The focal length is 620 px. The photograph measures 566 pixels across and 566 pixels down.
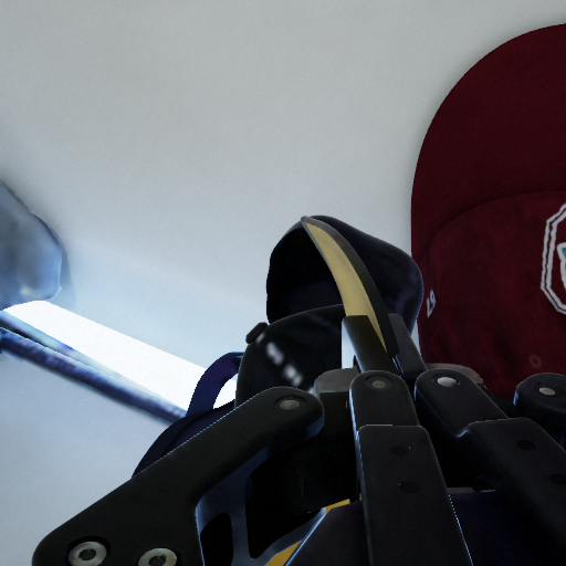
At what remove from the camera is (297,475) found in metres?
0.118

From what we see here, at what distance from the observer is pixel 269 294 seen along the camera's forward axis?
0.345m

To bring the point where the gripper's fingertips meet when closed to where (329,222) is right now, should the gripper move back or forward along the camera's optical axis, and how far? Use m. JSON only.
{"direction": "forward", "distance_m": 0.088}

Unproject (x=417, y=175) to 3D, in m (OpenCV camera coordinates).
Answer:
(0.077, -0.062, 0.355)

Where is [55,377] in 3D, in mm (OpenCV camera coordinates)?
(-205, 85, 557)

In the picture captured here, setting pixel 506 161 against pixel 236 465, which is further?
pixel 506 161

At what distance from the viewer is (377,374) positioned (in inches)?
5.04

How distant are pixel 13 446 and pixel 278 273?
0.992ft

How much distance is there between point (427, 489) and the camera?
86mm

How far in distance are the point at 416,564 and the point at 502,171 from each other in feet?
0.912

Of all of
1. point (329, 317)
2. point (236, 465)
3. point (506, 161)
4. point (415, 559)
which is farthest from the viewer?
point (506, 161)

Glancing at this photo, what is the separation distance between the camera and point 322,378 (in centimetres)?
13.9

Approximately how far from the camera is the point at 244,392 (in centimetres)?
30.2

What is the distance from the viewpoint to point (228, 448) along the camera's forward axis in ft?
0.344

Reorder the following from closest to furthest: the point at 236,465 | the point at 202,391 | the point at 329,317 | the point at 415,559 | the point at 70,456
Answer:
the point at 415,559 < the point at 236,465 < the point at 329,317 < the point at 202,391 < the point at 70,456

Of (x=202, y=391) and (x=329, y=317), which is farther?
(x=202, y=391)

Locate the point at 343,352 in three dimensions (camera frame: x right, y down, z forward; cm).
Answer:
(1.6, 1.9, 16.8)

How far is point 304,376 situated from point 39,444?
0.308 meters

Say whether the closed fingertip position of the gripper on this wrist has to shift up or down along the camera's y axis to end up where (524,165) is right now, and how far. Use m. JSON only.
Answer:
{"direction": "up", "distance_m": 0.078}

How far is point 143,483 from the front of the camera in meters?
0.096

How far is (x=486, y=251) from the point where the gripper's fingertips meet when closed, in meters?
0.169

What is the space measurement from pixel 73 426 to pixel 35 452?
3.6cm

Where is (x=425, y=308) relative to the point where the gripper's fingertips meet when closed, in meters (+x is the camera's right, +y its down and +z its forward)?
(0.063, -0.003, 0.207)

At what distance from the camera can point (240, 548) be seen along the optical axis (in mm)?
106

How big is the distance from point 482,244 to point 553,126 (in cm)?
6.6

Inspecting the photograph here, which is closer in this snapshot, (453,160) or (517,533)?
(517,533)

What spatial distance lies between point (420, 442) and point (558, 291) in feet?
0.758
